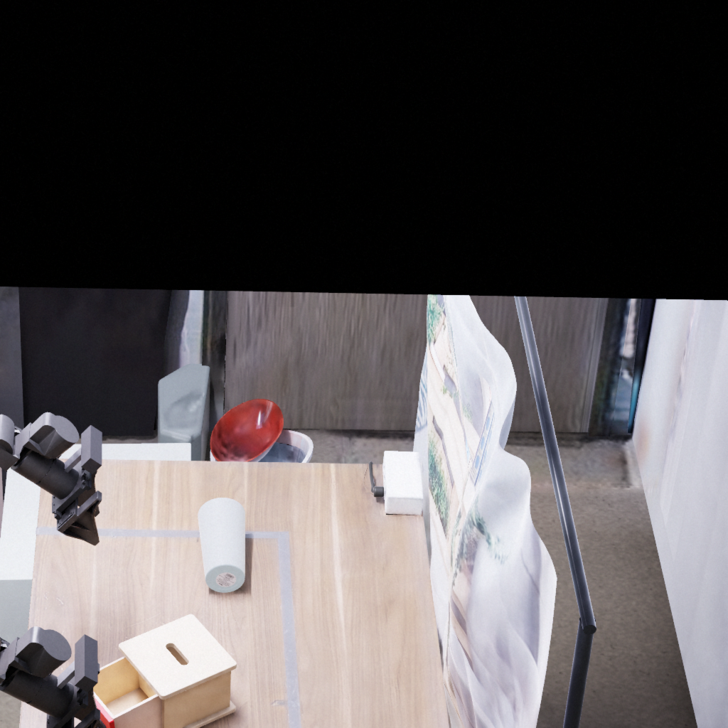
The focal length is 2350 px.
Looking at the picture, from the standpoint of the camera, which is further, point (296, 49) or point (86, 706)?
point (86, 706)

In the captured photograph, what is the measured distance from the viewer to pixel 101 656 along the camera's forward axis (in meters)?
4.156

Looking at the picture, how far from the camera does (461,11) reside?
9.191 ft

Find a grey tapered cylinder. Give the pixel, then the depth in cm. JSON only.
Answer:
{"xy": [213, 523], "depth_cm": 434.0}

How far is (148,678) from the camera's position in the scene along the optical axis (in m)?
3.960

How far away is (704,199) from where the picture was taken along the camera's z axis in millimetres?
2495

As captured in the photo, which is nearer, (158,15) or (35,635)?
(158,15)

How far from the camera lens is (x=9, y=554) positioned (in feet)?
17.242

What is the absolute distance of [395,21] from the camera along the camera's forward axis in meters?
2.772

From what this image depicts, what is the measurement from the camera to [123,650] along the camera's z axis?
4.012m

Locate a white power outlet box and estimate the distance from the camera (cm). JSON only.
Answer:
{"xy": [402, 493], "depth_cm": 449.1}

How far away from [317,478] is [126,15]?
1.952 metres

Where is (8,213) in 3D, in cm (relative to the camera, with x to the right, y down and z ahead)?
(-36.2, -15.3, 239.8)

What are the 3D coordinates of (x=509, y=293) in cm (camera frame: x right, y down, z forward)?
(14.9, -7.2, 240.4)

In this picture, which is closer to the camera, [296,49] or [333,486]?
[296,49]

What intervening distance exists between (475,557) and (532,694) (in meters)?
0.299

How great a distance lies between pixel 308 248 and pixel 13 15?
1.886 feet

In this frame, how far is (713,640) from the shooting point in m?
5.194

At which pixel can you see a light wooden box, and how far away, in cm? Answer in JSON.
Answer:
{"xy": [162, 655], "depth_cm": 400.6}

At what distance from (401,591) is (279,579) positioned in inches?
8.89
